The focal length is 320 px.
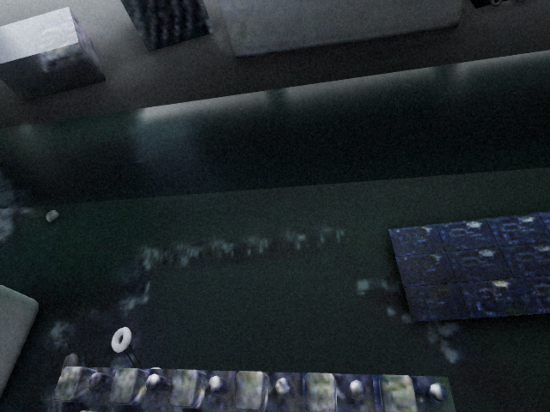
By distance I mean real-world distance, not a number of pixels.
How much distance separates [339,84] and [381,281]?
11.56 inches

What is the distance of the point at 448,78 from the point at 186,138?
1.175 ft

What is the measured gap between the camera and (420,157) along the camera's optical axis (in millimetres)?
344

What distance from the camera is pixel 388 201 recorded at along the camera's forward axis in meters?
0.321

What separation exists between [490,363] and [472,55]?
15.24 inches

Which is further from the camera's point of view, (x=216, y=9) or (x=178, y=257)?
(x=216, y=9)

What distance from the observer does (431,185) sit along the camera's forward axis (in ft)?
1.051

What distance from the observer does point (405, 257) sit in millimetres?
270

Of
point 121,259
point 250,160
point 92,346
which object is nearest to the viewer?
point 92,346

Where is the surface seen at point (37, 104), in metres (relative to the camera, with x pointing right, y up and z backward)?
(-0.457, 0.196, -0.609)

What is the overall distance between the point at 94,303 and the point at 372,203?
30.3 centimetres

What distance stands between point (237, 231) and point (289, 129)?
0.160 meters

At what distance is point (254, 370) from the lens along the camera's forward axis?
256 millimetres

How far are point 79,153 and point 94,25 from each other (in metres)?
0.505

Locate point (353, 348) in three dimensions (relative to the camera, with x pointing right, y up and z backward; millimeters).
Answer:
(62, -112, -250)

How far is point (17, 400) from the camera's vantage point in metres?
0.283

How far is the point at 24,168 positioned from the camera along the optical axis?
1.613 feet

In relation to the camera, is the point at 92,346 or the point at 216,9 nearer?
the point at 92,346

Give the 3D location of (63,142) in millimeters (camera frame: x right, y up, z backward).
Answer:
(-343, 104, -512)

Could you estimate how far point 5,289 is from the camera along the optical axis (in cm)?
30.0

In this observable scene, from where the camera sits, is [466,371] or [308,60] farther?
[308,60]

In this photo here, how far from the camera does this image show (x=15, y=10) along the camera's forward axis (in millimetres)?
1022

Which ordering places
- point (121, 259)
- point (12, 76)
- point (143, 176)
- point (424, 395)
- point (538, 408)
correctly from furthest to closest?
point (12, 76) → point (143, 176) → point (121, 259) → point (538, 408) → point (424, 395)
